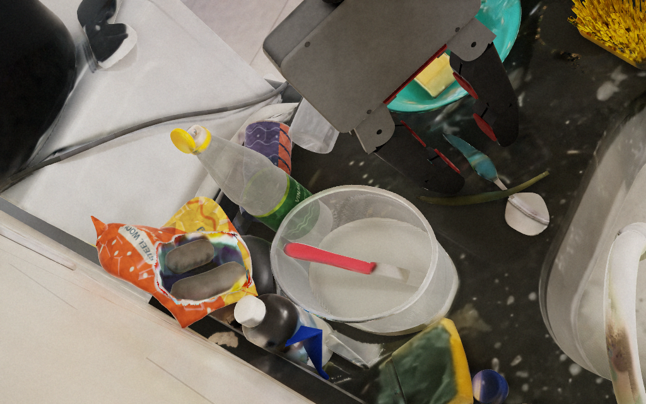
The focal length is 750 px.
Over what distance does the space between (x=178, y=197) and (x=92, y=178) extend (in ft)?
0.460

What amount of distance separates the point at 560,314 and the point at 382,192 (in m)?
0.228

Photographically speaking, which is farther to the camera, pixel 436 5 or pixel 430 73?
pixel 430 73

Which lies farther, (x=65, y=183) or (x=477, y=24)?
(x=65, y=183)

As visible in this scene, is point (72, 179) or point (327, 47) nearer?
point (327, 47)

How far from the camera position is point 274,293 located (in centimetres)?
84.3

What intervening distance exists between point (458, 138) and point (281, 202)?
0.222 meters

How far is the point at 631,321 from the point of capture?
1.451ft

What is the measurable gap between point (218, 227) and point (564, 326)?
38.8 centimetres

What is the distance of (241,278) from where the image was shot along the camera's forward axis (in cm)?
80.3

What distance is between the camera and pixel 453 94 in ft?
3.021

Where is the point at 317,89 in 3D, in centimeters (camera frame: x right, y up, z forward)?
(-0.5, 9.9, 65.6)

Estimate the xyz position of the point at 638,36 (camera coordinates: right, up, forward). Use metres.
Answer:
(0.337, 0.176, 0.801)

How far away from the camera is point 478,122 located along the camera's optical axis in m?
0.822

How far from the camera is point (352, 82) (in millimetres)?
668

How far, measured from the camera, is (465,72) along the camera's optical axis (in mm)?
744

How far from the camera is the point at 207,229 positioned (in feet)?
2.718
